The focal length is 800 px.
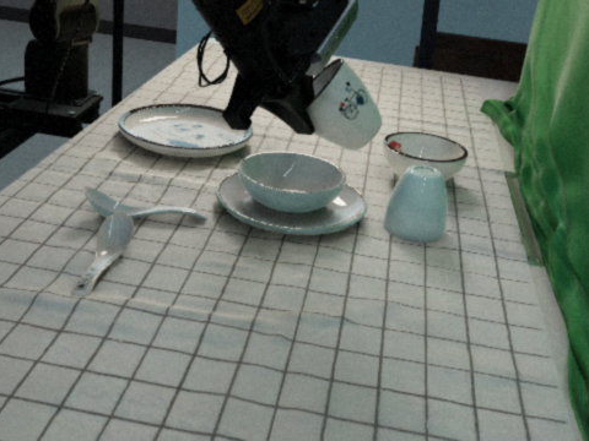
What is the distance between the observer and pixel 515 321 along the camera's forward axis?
783 mm

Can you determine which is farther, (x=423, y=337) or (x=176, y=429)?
(x=423, y=337)

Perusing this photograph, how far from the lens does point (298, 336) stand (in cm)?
71.4

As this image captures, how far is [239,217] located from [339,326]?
20.2 centimetres

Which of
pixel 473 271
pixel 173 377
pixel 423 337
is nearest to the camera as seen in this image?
pixel 173 377

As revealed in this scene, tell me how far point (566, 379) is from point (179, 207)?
44.2cm

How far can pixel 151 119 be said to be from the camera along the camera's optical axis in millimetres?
1167

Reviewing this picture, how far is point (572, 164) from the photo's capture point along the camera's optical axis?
92.4 cm

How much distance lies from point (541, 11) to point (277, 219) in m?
0.656

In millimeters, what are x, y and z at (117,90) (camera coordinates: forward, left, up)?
(1881, 420, 309)

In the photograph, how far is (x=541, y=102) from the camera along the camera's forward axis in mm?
1183

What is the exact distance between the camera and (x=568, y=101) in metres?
0.962

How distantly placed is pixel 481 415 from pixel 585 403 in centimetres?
9.2

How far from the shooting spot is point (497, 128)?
1350mm

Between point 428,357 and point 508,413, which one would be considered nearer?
point 508,413

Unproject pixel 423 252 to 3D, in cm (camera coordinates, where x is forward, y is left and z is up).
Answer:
(89.4, -14.4, -3.6)

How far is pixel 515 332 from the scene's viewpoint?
76.4cm
